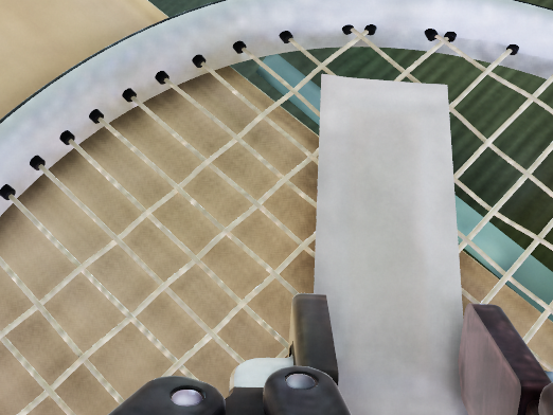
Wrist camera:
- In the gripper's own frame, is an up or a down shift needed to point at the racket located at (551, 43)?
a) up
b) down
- a)
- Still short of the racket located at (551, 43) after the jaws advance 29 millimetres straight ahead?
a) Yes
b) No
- a)
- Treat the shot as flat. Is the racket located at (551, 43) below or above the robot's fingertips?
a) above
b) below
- a)
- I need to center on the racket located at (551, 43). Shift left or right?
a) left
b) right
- b)
